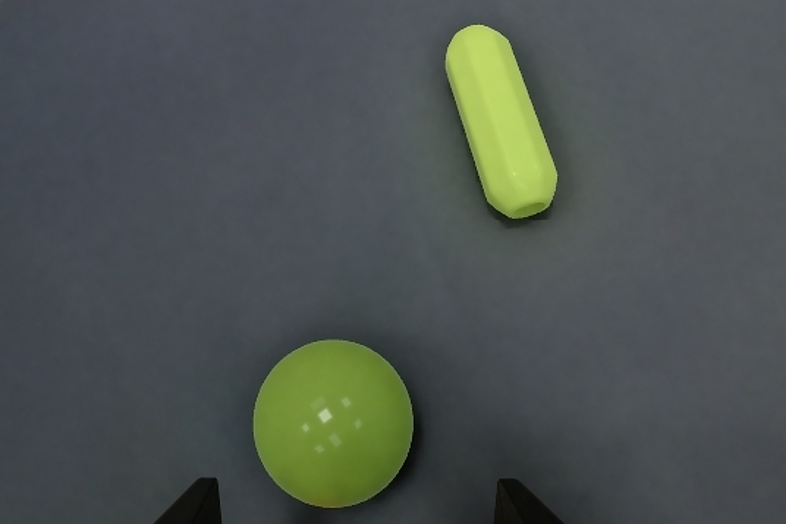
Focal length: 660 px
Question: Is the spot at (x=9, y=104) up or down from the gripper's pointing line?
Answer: Up.

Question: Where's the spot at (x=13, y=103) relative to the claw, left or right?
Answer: Left.

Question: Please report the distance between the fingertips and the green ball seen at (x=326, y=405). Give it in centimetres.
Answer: 2.9 cm.

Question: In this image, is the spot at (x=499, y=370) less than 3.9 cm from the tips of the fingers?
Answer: No.

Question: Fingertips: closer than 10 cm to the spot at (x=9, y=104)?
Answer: No.

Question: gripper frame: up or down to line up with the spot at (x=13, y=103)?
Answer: Up.

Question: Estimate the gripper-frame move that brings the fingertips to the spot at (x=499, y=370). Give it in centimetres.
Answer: Right by 3.6 cm; down by 1.4 cm; forward by 5.8 cm.

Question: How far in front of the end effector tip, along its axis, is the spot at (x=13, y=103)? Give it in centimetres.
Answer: 12.6 cm.

